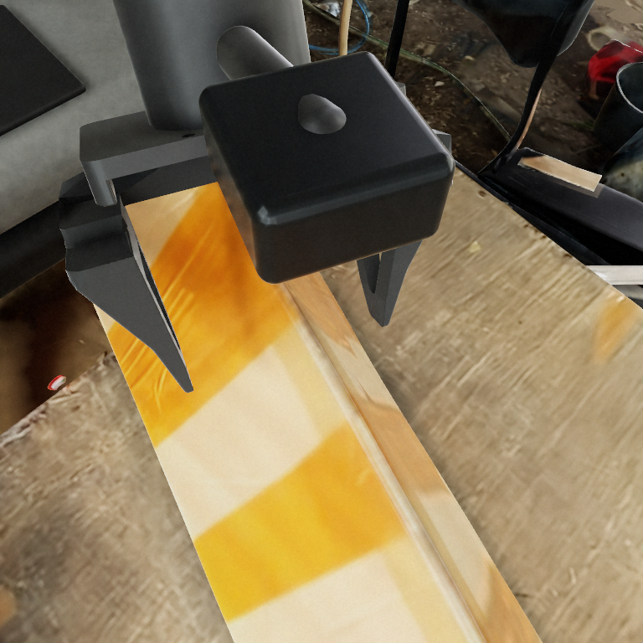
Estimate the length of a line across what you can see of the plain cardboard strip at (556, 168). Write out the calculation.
Real span ≈ 9.5 cm
Edges: (521, 156), (598, 183)
Span in the image = sqrt((598 - 521)^2 + (183 - 156)^2) = 82 px
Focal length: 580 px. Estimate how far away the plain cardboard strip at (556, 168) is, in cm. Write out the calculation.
Distance from the camera = focal length * real span / span in the image = 580 * 9.5 / 82 = 67.2 cm
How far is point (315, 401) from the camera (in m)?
0.24
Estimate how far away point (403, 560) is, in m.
0.21
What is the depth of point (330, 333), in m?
0.29
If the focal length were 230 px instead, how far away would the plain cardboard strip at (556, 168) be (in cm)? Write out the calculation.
Distance from the camera = focal length * real span / span in the image = 230 * 9.5 / 82 = 26.6 cm
